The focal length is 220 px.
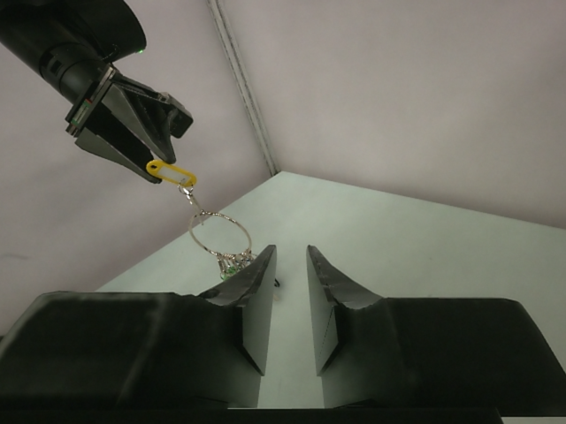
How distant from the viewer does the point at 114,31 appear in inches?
10.67

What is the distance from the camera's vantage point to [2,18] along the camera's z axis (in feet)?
0.76

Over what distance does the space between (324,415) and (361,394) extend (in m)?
0.03

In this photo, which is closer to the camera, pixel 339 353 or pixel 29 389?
pixel 29 389

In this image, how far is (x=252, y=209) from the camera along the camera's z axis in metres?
0.58

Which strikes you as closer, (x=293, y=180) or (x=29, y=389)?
(x=29, y=389)

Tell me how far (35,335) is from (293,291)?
0.33 m

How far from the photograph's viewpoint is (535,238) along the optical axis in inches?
10.95

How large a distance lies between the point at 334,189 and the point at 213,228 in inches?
12.32

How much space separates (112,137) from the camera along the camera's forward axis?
24.3 cm

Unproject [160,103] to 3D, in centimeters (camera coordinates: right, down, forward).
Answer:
(-14.4, -12.9, 28.0)

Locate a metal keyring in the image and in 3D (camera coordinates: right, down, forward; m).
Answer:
[233, 258], at (-0.065, 0.064, 0.314)

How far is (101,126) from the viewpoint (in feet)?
0.81

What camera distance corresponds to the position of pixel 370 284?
30.5cm

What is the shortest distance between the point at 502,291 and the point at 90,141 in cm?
47.0

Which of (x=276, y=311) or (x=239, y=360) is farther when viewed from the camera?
(x=276, y=311)

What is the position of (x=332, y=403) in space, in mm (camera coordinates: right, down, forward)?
(18, 66, 76)

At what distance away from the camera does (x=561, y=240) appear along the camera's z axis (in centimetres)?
26.5
